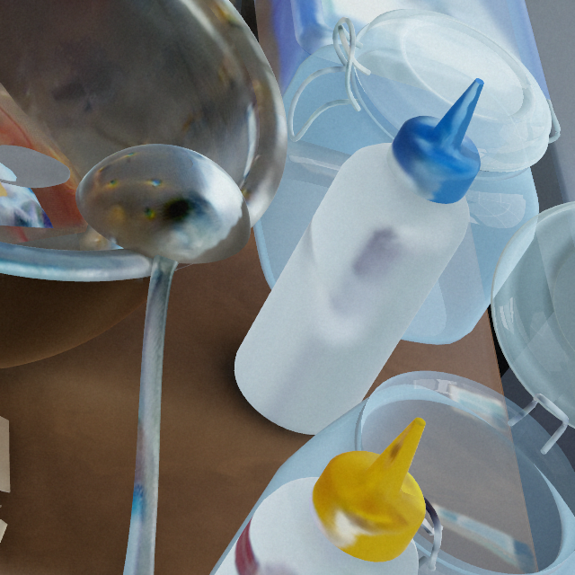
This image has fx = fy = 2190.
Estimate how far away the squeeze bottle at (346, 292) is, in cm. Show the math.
True span ≈ 5.4 cm
Edges: (290, 257), (406, 329)
Apparent span = √((406 − 290)² + (329 − 257)²) = 137 px
Depth = focal length × true span / apparent span = 2190 × 5.4 / 137 = 86.3 cm
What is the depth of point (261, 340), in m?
0.883
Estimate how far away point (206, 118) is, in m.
0.906
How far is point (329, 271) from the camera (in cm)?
84.7
